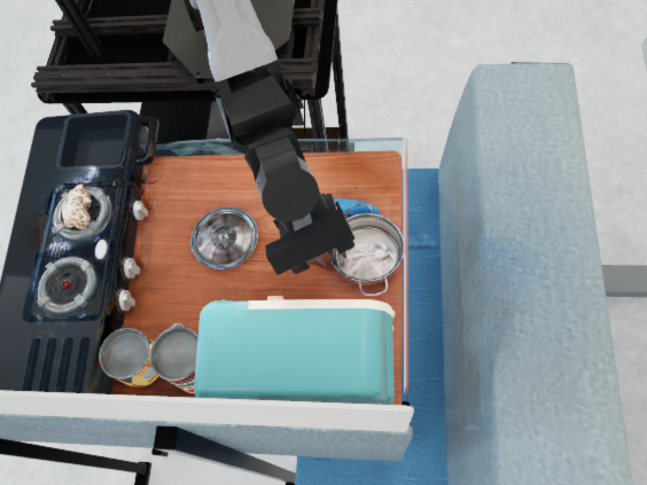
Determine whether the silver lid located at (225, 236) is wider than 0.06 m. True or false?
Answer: True
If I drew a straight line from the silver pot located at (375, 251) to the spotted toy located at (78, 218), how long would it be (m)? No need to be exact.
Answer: Around 0.41 m
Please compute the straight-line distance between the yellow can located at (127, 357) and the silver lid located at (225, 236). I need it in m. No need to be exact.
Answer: Around 0.21 m
